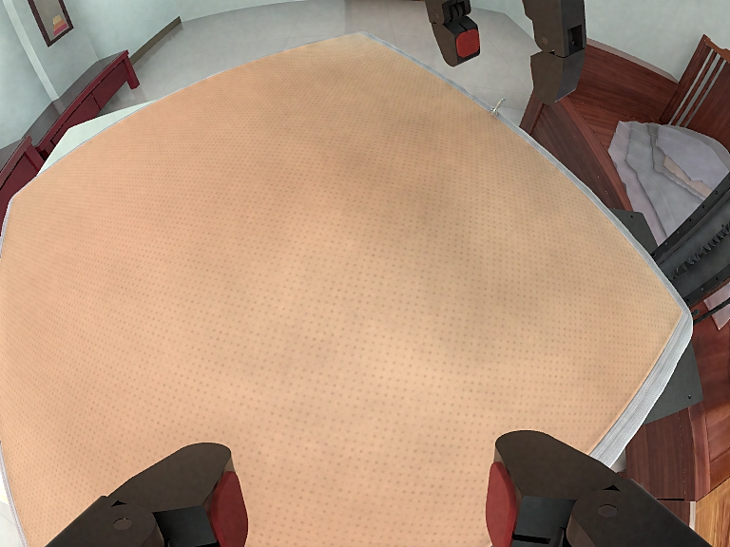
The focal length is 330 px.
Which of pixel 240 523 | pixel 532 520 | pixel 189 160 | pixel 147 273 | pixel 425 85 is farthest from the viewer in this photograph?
pixel 425 85

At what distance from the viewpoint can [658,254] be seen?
482 mm

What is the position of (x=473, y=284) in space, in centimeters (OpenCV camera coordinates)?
(7.9, 0.8, 23.1)

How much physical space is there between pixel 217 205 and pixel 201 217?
17mm

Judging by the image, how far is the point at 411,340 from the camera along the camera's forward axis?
21.1 cm

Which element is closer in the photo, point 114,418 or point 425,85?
point 114,418

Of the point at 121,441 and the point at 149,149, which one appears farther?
the point at 149,149

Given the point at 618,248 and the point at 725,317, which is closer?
the point at 618,248

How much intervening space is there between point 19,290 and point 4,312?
3.5 cm

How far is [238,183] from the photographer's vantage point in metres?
0.279

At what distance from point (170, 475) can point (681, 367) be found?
0.857 metres

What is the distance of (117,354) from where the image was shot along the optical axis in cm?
19.9

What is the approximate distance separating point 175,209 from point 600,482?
13.31 inches

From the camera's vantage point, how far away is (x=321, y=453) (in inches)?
6.91

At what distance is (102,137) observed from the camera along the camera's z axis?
0.338 m

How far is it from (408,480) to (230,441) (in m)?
0.110

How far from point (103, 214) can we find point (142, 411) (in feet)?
0.704

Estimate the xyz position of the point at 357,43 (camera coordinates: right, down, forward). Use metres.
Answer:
(-0.011, -0.362, 0.435)

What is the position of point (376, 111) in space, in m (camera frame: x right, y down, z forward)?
(0.013, -0.177, 0.333)

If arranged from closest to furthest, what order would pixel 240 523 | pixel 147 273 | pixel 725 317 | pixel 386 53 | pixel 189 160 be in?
1. pixel 240 523
2. pixel 147 273
3. pixel 189 160
4. pixel 386 53
5. pixel 725 317

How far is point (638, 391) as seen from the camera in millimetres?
185

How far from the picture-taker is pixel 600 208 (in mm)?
273

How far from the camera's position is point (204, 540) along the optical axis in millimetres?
75
